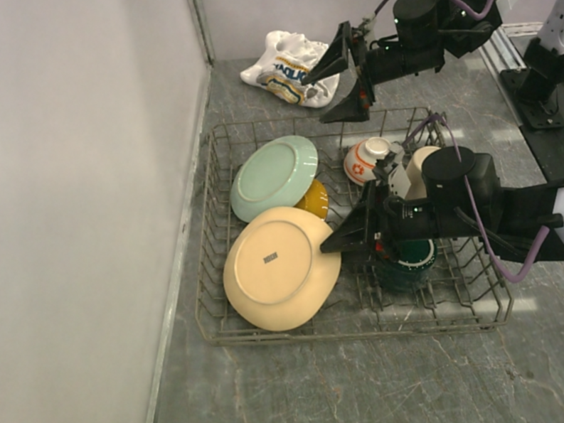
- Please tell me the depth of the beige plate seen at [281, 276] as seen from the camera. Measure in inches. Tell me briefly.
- Maybe 21.2in.
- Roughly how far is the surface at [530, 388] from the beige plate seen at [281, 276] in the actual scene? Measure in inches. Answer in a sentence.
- I'd say 15.3in.
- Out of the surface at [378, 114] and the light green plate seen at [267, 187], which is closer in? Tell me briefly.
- Should be the light green plate seen at [267, 187].
